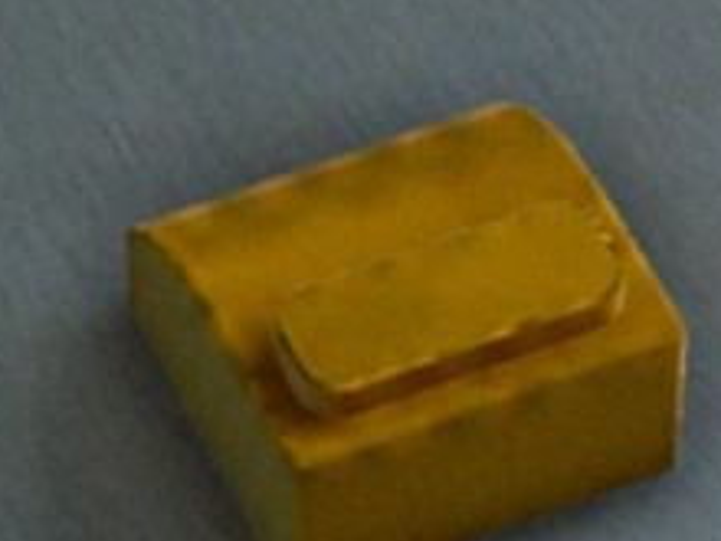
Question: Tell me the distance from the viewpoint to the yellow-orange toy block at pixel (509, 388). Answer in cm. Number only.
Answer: 45.5

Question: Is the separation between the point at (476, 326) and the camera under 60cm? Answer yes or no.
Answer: Yes.

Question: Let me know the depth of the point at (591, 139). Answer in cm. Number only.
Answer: 49.1

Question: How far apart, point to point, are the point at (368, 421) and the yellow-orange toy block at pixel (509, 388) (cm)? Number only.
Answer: 1.0

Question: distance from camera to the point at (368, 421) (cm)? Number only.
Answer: 45.3

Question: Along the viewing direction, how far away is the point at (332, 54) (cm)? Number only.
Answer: 49.6

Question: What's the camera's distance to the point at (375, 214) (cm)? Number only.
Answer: 46.5

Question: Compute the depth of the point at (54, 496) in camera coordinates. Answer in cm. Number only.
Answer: 47.0

